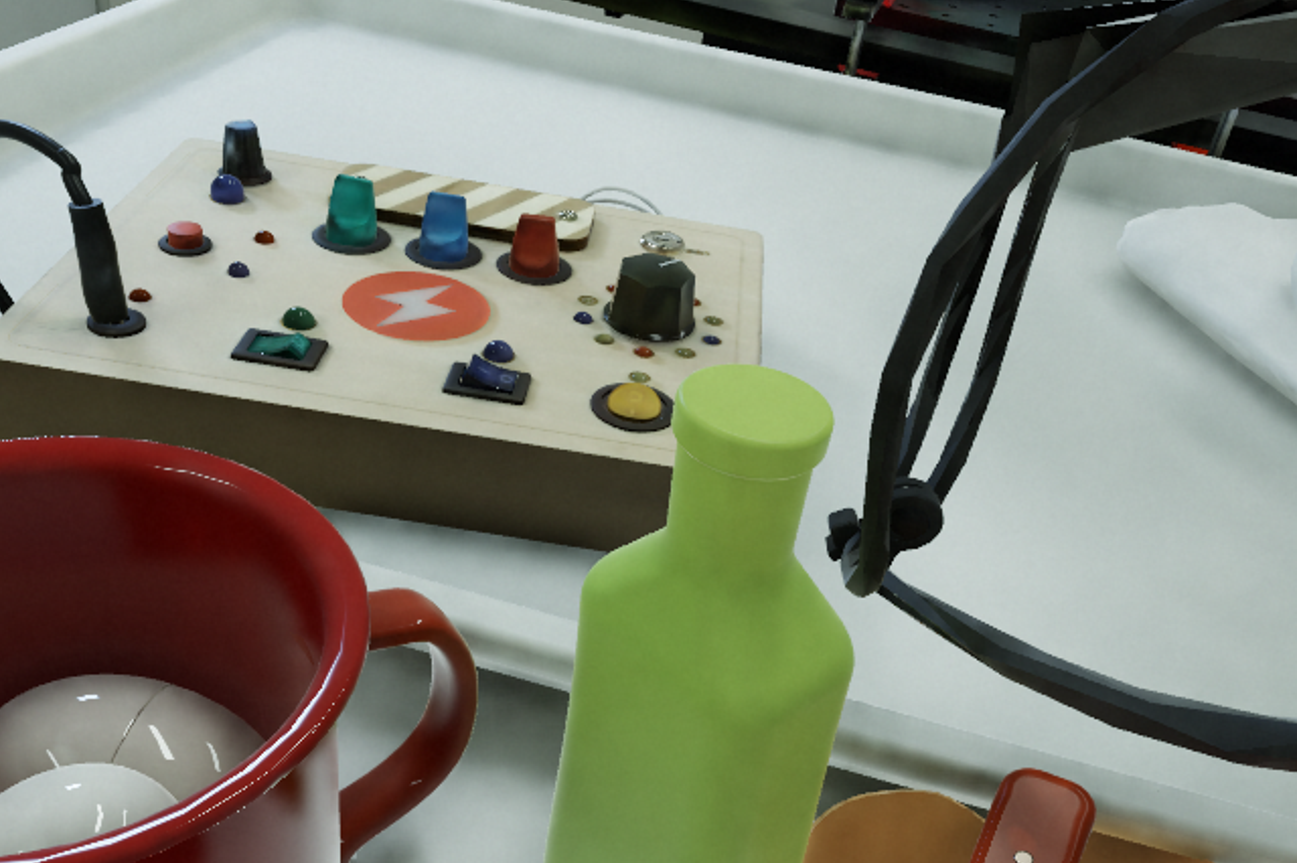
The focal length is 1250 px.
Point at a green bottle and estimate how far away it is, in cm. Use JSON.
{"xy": [746, 667], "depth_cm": 17.4}
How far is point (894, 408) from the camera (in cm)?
18.5
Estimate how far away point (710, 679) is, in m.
0.174
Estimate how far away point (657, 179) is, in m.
0.534
